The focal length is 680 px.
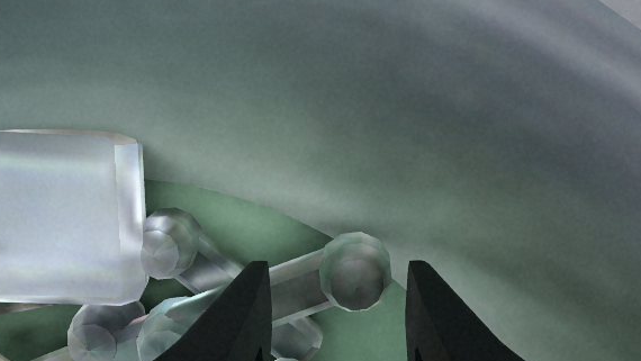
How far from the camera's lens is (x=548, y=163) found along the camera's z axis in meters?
0.082

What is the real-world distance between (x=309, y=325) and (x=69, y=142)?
64 mm

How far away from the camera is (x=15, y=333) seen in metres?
0.157

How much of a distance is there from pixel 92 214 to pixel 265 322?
1.78 inches

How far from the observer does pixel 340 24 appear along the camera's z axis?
7.5 cm

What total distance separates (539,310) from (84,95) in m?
0.089

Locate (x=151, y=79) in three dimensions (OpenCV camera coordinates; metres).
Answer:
(-0.026, -0.015, 0.102)

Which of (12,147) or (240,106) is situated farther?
(12,147)

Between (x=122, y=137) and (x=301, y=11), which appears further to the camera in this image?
(x=122, y=137)

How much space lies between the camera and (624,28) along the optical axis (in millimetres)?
70

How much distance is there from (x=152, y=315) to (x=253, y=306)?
0.158ft

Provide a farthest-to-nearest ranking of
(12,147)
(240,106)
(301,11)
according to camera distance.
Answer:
(12,147) → (240,106) → (301,11)

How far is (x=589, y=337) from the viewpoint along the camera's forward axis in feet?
0.389

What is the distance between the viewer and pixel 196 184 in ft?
0.494

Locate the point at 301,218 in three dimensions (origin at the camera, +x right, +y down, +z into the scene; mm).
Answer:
(-4, 8, 151)

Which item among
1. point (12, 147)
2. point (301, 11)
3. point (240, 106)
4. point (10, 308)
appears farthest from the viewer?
point (10, 308)

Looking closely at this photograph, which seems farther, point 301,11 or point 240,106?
point 240,106

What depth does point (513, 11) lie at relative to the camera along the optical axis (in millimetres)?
68

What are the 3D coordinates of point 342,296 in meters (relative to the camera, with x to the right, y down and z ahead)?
(0.004, 0.021, 0.122)

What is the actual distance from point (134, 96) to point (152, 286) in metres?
0.057

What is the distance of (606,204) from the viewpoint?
3.21 inches

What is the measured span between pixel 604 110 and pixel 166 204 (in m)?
0.104

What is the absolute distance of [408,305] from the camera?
0.115 metres
